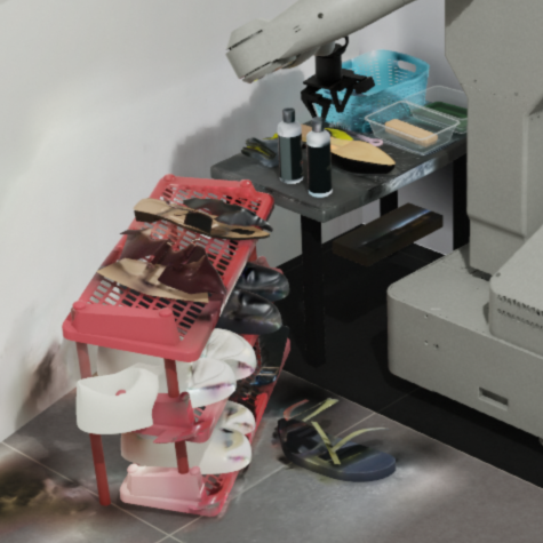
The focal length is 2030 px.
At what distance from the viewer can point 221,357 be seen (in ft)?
13.200

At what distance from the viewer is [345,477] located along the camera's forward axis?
407.2cm

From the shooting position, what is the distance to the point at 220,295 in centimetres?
397.0

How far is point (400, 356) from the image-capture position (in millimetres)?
4302

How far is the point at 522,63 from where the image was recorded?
3973 millimetres

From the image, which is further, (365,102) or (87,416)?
(365,102)

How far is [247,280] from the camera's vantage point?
4.254 metres

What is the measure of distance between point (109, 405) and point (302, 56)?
2.580 feet

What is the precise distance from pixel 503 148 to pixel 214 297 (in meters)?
0.666

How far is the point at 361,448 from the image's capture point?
414.2 centimetres

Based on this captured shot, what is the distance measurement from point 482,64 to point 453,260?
1.708 feet

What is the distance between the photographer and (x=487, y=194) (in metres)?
4.171

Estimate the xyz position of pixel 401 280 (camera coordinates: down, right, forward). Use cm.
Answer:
(1.9, 27.8, 431.9)

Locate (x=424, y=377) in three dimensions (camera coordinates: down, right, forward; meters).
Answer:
(0.224, 0.323, 4.272)

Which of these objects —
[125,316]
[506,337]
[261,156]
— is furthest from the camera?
[261,156]

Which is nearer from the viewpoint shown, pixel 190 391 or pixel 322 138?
pixel 190 391

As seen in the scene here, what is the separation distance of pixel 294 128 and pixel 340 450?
0.692 m
